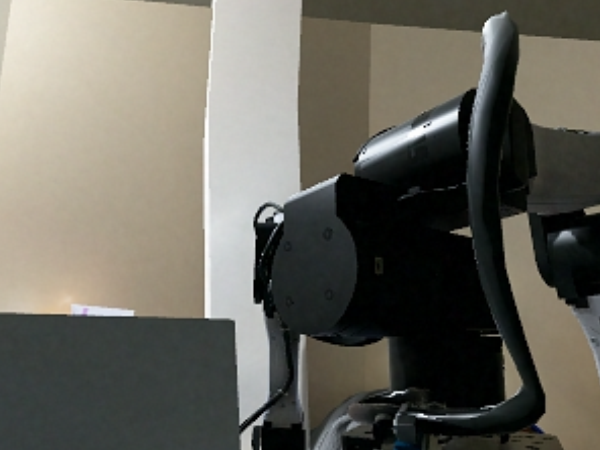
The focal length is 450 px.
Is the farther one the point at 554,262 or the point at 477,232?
the point at 554,262

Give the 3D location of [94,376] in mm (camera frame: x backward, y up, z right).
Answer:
(-258, -98, -134)

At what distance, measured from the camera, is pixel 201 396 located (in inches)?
9.50

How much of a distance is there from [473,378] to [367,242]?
0.10 metres

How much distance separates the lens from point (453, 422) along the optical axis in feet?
0.52

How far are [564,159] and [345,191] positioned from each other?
8.49 inches

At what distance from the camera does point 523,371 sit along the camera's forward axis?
14.0 cm

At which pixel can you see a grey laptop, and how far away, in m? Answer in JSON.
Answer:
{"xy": [146, 426], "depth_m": 0.252}

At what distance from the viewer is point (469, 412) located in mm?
158

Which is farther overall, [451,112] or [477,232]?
[451,112]

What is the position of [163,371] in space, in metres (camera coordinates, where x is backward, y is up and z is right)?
(-0.246, -0.088, -0.083)

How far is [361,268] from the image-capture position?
0.19 meters

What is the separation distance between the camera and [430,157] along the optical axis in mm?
258

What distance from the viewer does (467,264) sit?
245 mm

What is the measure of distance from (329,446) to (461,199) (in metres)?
0.96

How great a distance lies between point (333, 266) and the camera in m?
0.20

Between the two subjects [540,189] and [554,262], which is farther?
[554,262]

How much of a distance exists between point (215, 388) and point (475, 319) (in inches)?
5.54
